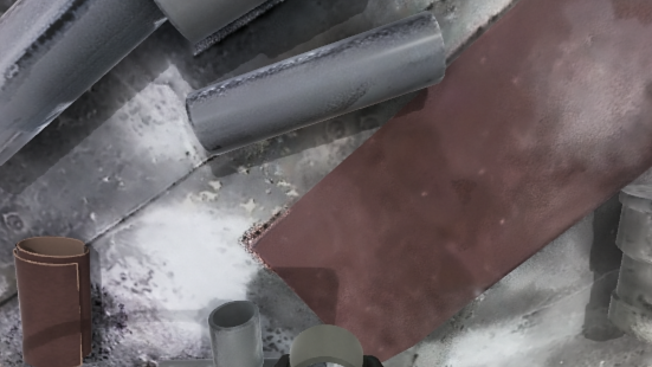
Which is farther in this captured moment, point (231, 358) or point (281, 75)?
point (231, 358)

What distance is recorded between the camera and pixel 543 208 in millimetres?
151

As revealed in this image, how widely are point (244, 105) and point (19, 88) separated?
8.0 cm

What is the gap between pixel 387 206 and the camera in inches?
6.04

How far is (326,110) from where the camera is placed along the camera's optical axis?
0.125 meters

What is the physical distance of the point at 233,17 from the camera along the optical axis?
0.400 ft

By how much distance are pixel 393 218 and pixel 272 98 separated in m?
0.079

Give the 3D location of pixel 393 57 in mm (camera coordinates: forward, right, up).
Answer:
(116, 24, 45)

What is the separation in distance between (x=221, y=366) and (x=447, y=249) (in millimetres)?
123

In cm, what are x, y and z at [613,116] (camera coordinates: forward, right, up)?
(14.2, 12.7, 2.9)

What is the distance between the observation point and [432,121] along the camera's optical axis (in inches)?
5.69

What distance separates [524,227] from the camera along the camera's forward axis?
15.3 cm

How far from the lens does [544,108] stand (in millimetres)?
142

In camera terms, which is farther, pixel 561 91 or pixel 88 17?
pixel 561 91

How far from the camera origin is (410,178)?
150 millimetres

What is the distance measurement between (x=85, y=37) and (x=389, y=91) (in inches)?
4.32

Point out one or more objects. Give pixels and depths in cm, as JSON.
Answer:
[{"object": "rolled brown sandpaper", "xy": [52, 328], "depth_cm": 15.2}, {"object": "small grey plastic ring", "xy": [347, 354], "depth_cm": 8.1}]

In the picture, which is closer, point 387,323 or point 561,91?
point 561,91
